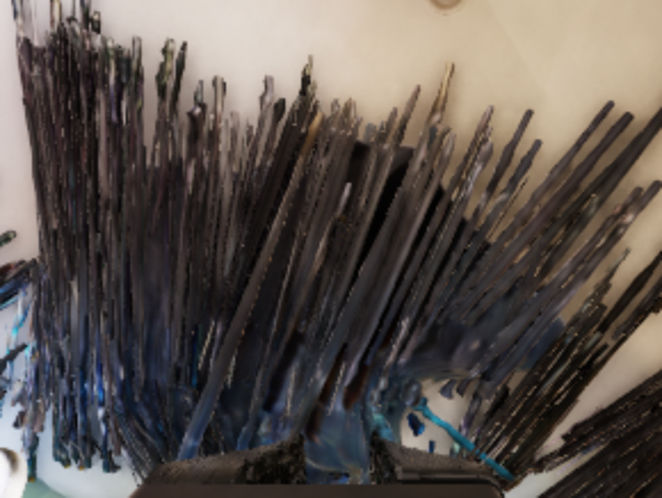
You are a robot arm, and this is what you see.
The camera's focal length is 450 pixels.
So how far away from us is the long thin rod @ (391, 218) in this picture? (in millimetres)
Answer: The long thin rod @ (391, 218) sits about 221 millimetres away.
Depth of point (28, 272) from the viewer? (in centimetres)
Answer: That's 25.0 centimetres.
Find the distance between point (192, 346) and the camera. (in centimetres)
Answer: About 24.7 centimetres.
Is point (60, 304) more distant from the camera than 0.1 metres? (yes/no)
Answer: yes
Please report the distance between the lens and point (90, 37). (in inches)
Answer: 9.2 inches.
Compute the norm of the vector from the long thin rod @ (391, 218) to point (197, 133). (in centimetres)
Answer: roughly 10.7 centimetres
